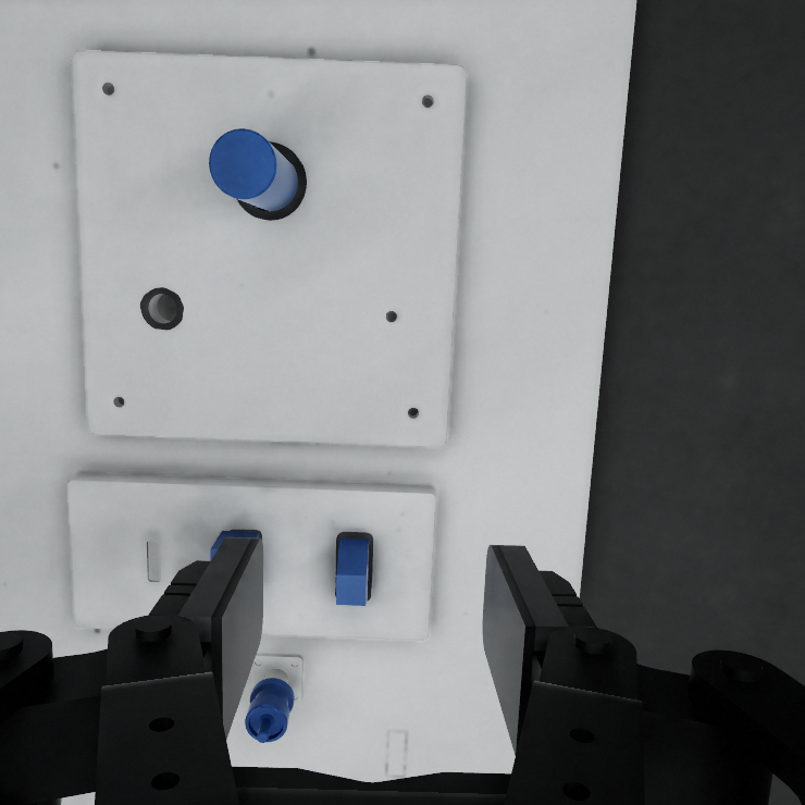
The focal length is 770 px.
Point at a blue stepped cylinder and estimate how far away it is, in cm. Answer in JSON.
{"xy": [263, 718], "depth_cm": 24.0}
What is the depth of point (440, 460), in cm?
25.0
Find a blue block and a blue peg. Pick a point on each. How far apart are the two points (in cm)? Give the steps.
Blue block: pixel (349, 591), depth ~ 23.2 cm
Blue peg: pixel (264, 183), depth ~ 18.3 cm
Offset in the image plane ~ 10.9 cm
Depth offset = 23.2 - 18.3 = 4.9 cm
Straight-line distance = sqrt(offset in the image plane**2 + depth offset**2) = sqrt(10.9**2 + 4.9**2) = 12.0 cm
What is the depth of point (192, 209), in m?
0.225
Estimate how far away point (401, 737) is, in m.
0.270
